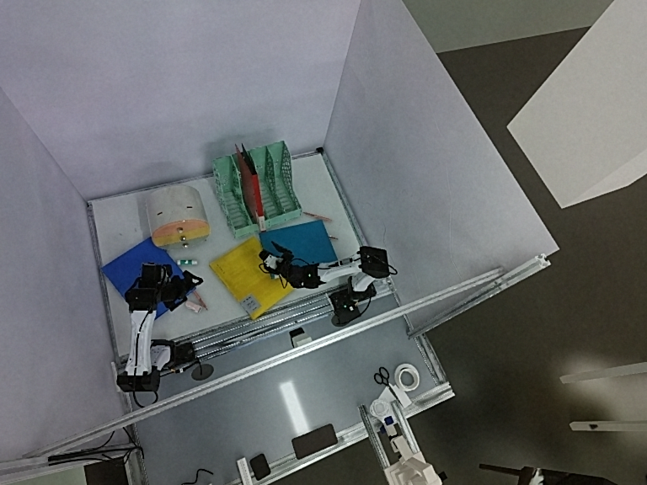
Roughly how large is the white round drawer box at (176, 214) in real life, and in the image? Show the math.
Physical span ≈ 26.9 cm
Edges: (171, 186), (183, 248)
Span in the image = √((183 - 171)² + (248 - 186)²) = 63 px
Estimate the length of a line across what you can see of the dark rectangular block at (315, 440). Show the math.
Physical span ≈ 16.6 cm
Edges: (294, 450), (335, 433)
Span in the image = √((335 - 294)² + (450 - 433)²) = 44 px
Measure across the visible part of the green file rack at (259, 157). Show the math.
Physical span ≈ 36.4 cm
Edges: (266, 144), (285, 222)
Span in the image = √((285 - 266)² + (222 - 144)²) = 80 px
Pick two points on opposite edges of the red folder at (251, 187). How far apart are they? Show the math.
Physical span ≈ 34.5 cm
Edges: (244, 146), (258, 226)
Span in the image = √((258 - 244)² + (226 - 146)²) = 81 px
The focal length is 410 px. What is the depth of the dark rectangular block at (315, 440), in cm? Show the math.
Depth = focal length · physical span / span in the image = 410 · 16.6 / 44 = 154.7 cm
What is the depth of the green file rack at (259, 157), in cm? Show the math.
Depth = focal length · physical span / span in the image = 410 · 36.4 / 80 = 186.6 cm
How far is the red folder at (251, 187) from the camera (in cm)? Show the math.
Depth = focal length · physical span / span in the image = 410 · 34.5 / 81 = 174.6 cm
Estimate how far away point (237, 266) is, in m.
1.778
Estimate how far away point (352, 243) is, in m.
1.930
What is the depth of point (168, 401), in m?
0.862
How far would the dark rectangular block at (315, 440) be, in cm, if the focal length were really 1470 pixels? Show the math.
Depth = focal length · physical span / span in the image = 1470 · 16.6 / 44 = 554.6 cm
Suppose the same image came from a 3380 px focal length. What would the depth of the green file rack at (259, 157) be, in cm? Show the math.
Depth = focal length · physical span / span in the image = 3380 · 36.4 / 80 = 1537.9 cm
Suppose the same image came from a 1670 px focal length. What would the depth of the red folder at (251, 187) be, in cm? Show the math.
Depth = focal length · physical span / span in the image = 1670 · 34.5 / 81 = 711.3 cm
